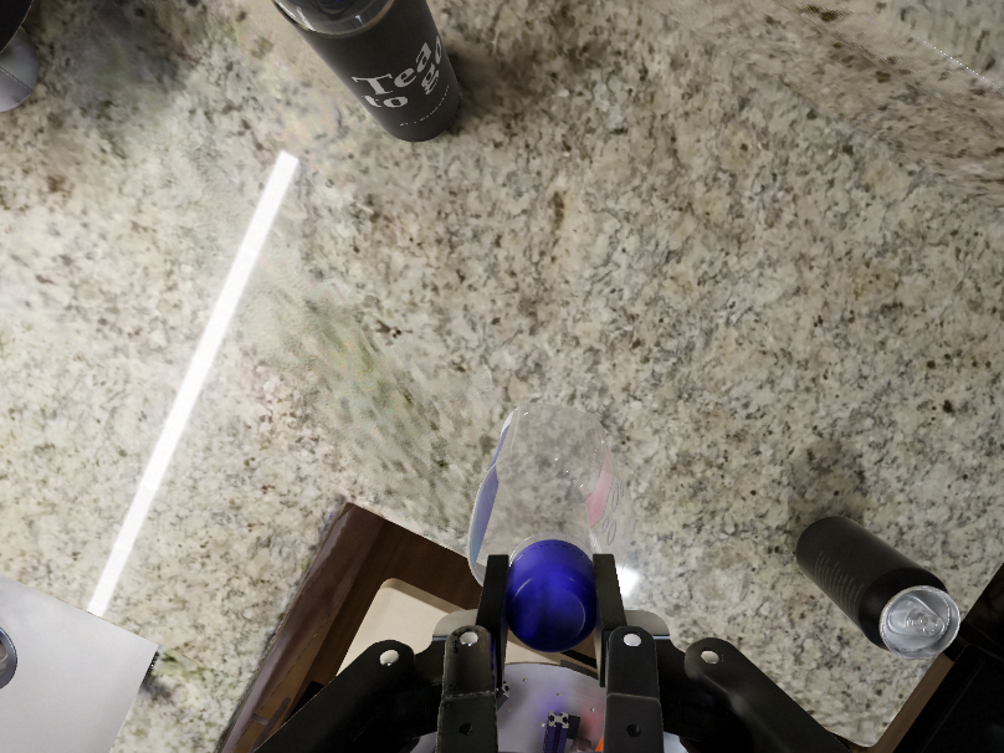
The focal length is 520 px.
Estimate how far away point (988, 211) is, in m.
0.434
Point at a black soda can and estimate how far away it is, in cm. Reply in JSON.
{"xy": [864, 568], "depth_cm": 38.5}
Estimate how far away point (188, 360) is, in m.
0.447
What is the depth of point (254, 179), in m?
0.425
